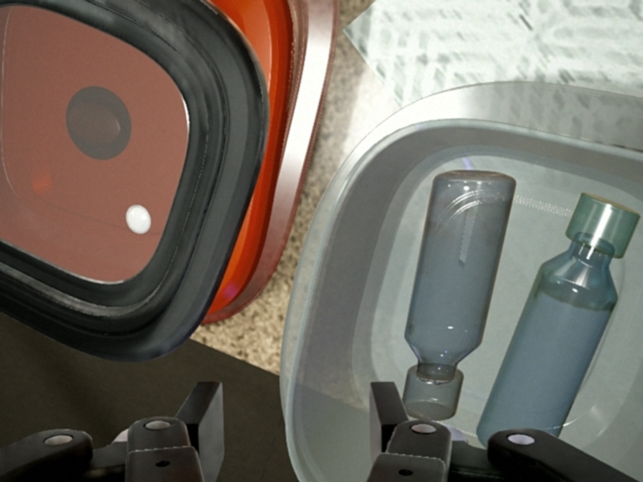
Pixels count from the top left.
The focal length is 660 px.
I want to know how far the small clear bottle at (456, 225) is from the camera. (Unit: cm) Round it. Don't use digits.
Twenty-seven centimetres.
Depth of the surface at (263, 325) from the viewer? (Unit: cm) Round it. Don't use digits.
Thirty-four centimetres.
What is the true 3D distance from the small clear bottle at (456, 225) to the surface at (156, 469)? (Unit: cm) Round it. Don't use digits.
Nineteen centimetres.
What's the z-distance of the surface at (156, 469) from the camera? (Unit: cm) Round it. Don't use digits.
Ten centimetres.
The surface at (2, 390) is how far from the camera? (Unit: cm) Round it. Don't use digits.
One hundred fifty-two centimetres.
